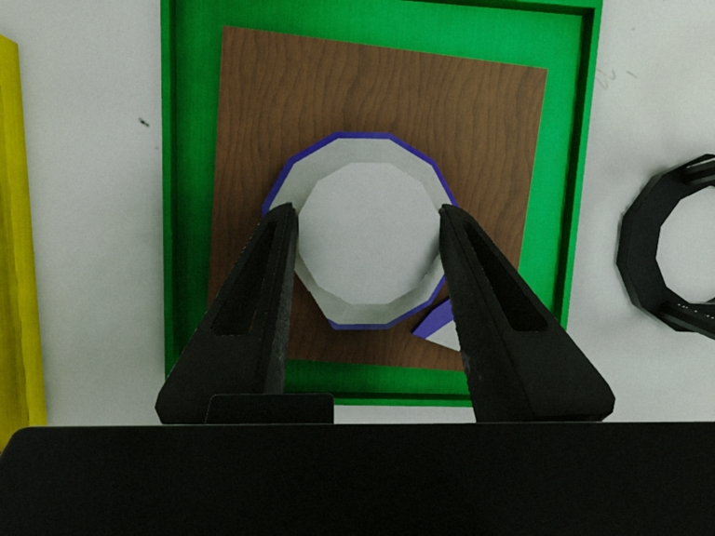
What's the z-distance of the tripod at pixel [640, 267] from the camera?
8 inches
The broken dish at pixel [373, 179] or the spot at [579, 85]: which one is farther away from the camera?
the spot at [579, 85]
Who is nearer to the camera, the spot at [244, 365] or the spot at [50, 276]?
the spot at [244, 365]
